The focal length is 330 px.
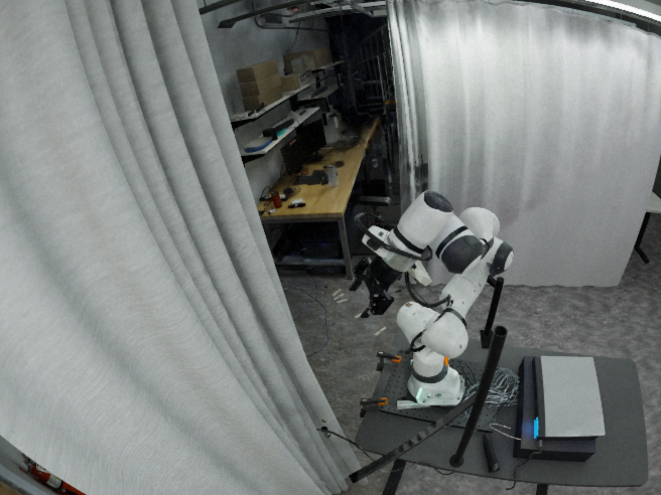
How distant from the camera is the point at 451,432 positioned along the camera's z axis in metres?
1.023

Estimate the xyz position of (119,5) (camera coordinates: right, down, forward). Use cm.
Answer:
(-34.0, -40.7, 36.5)

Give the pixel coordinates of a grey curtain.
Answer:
(195, 184)

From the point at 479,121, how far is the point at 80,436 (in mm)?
2599

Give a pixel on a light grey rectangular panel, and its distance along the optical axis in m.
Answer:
(553,377), 0.961 m

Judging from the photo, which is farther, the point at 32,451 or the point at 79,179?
the point at 79,179

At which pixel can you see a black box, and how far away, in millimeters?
(522, 429), 879 millimeters

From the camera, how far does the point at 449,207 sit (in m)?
0.647

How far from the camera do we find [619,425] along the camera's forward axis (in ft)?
2.662

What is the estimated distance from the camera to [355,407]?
2.148 m

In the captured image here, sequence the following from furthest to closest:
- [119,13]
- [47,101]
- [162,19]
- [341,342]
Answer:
[341,342]
[162,19]
[119,13]
[47,101]

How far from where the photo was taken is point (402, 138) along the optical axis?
2368 millimetres

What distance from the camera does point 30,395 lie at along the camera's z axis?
268 mm

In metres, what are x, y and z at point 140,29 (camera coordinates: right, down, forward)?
(-0.308, -0.367, 0.403)

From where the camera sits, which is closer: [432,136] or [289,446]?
[289,446]

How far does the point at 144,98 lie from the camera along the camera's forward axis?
1.521 feet

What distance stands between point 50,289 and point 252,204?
0.531 m

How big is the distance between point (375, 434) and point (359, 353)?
148.5 centimetres

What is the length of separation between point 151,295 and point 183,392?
258mm

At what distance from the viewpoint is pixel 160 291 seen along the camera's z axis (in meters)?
0.466
